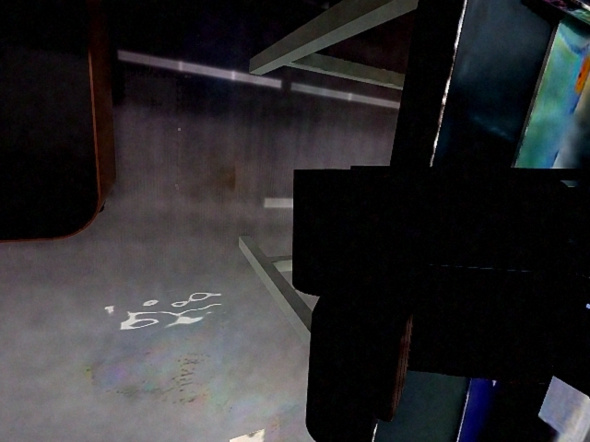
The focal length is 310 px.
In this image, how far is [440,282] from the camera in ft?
0.21

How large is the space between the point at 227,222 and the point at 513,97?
0.77m

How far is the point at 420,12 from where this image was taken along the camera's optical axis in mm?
126

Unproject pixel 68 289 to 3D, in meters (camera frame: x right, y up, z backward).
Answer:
(-0.539, -0.164, -0.732)

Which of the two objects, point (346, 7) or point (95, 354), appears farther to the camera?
point (95, 354)

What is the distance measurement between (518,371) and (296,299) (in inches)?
20.31

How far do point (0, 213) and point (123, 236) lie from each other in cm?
32.2

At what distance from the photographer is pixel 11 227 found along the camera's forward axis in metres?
0.44

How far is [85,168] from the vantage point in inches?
17.81

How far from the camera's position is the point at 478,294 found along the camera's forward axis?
64 mm

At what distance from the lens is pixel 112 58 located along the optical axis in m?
0.64

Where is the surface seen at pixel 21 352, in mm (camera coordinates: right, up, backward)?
(-650, -312, -730)

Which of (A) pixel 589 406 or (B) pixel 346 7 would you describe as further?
(B) pixel 346 7

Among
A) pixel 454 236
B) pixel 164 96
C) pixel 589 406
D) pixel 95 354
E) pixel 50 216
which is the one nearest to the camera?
pixel 454 236

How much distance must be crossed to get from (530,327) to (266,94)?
0.81 m

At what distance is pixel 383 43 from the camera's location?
875 millimetres

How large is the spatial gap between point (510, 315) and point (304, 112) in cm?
84.1

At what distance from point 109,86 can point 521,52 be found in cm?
66.8

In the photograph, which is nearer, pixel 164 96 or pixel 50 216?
pixel 50 216

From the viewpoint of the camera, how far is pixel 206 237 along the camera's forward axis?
83.1 cm

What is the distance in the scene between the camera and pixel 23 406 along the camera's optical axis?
76.7 centimetres

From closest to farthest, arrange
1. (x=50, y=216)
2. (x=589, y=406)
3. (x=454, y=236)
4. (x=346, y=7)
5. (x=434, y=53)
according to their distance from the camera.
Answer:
1. (x=454, y=236)
2. (x=434, y=53)
3. (x=589, y=406)
4. (x=346, y=7)
5. (x=50, y=216)

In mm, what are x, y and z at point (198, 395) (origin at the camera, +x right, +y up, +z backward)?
(-303, -550, -967)
